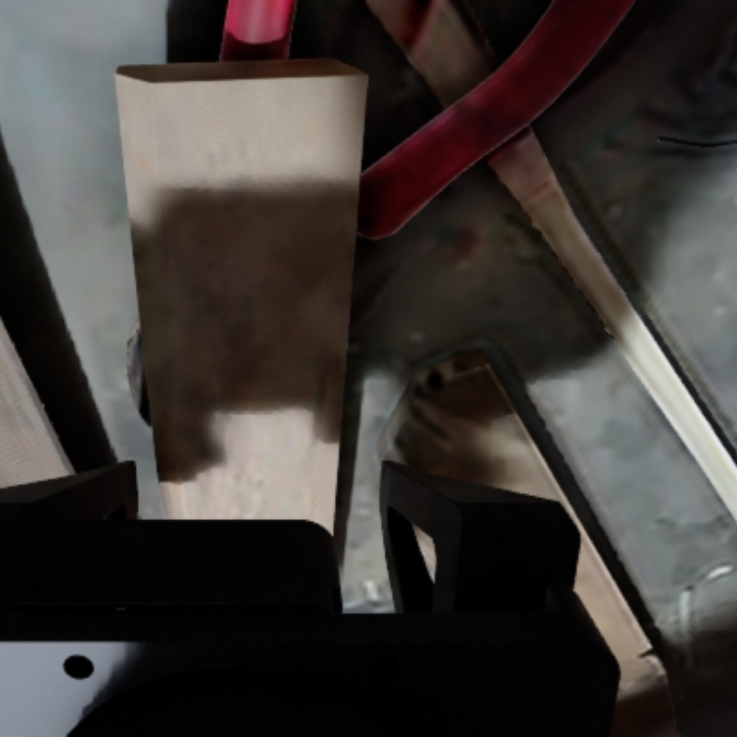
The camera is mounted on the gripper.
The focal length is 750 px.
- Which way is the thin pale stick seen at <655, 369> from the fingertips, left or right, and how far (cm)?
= 11.4 right
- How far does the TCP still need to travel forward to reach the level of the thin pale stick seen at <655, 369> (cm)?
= 2.2
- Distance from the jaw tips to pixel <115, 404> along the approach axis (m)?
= 0.015
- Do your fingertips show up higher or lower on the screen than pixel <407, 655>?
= higher
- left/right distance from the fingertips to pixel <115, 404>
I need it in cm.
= 4.1 left
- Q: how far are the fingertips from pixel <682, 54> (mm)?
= 146
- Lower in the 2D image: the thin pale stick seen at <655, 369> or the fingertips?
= the fingertips
